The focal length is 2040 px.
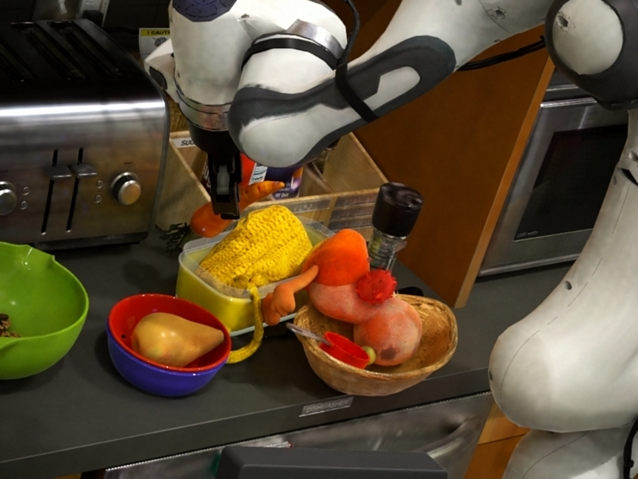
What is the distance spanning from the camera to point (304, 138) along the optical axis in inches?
77.93

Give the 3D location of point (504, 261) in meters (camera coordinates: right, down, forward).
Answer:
(0.246, 0.029, 2.695)

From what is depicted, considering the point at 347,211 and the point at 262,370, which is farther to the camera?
the point at 347,211

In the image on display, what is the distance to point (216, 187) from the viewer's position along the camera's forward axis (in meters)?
2.198

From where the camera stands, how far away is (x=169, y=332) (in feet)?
7.354

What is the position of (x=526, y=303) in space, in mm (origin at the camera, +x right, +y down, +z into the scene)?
(273, 84, 2685)

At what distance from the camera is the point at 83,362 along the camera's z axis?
2.271 m

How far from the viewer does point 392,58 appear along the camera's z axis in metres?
1.898

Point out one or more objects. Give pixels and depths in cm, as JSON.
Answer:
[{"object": "blue bowl", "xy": [181, 383], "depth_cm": 223.6}, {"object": "orange carrot", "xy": [207, 229], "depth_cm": 241.8}]

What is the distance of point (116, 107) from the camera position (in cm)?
239.2

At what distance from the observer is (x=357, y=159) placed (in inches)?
106.82

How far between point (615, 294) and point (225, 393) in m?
0.615

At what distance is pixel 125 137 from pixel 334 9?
457 millimetres

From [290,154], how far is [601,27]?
388 millimetres

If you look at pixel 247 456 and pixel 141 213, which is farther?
pixel 141 213

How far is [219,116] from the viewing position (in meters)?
2.115

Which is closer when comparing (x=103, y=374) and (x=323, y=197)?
(x=103, y=374)

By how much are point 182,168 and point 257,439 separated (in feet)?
1.286
